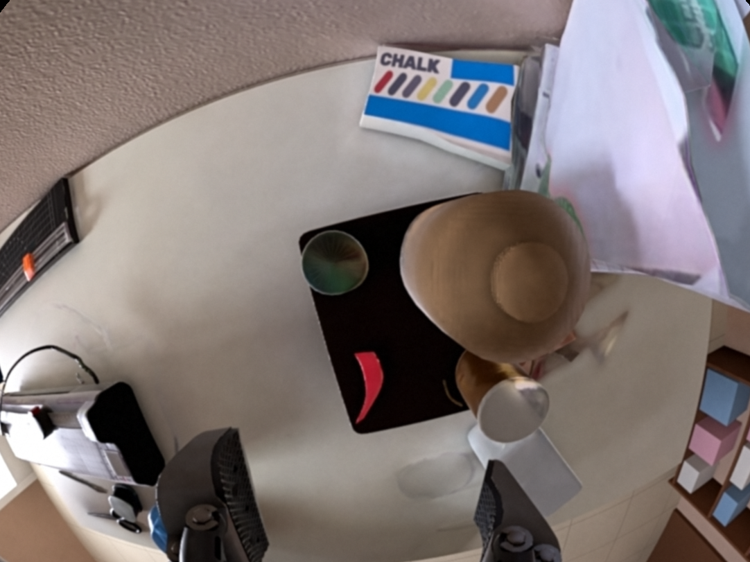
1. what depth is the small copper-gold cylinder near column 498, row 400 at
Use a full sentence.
The small copper-gold cylinder near column 498, row 400 is at a depth of 16.3 centimeters.
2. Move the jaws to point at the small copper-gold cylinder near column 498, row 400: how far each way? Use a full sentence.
Before approaching the small copper-gold cylinder near column 498, row 400, the arm must first move 6.9 centimeters right and 0.2 centimeters up.
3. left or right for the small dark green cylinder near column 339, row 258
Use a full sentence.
For alignment with the small dark green cylinder near column 339, row 258, the direction of travel is left.
